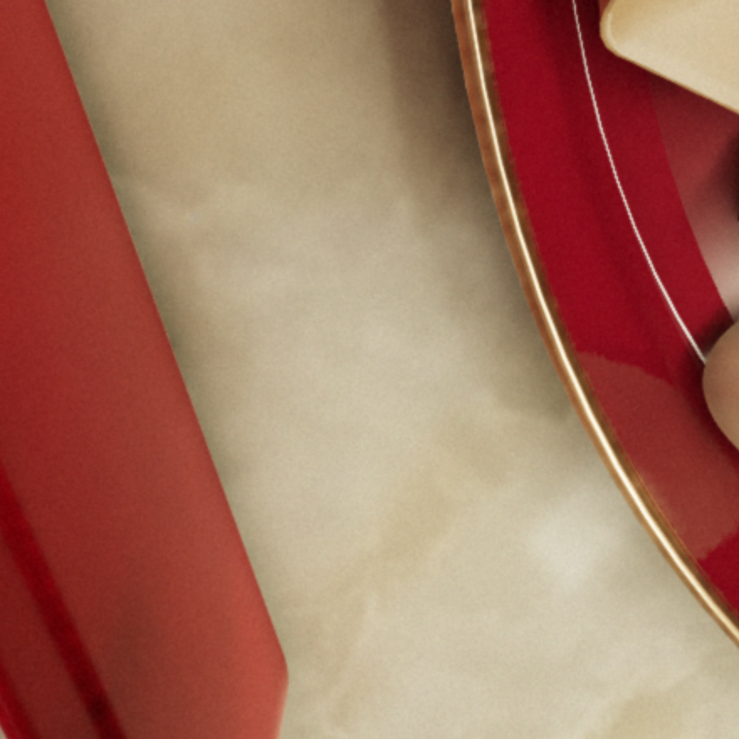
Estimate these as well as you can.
Tell me the distance from the viewpoint to the spot at (115, 276). -> Around 130 mm
Tell me the distance from the viewpoint to the spot at (501, 106). -> Around 101 mm
Tell me the distance from the viewpoint to the spot at (321, 199). -> Around 136 mm
Tell me the distance from the viewpoint to the spot at (9, 659). -> Around 95 mm
Tell me the distance from the viewpoint to the spot at (417, 612). -> Around 165 mm
Tell me the distance from the viewpoint to the spot at (385, 94). -> Around 130 mm
Is the camera more than 300 mm away from the spot at (388, 489)? Return a boolean. -> False
How far is it from the spot at (501, 106) over to the spot at (385, 94)? -> Around 32 mm
